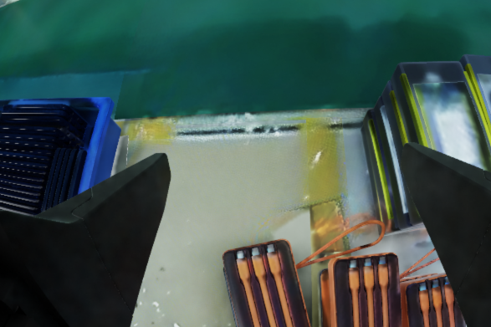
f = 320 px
If you compare the surface at (x=253, y=118) and the orange black power bank at (x=281, y=326), the one nearest the gripper jaws is the orange black power bank at (x=281, y=326).
To bring the tool in line with the surface at (x=239, y=43), nudge it left.
Only counting the approach direction, the surface at (x=239, y=43) is forward of the fingertip plane by 40cm.
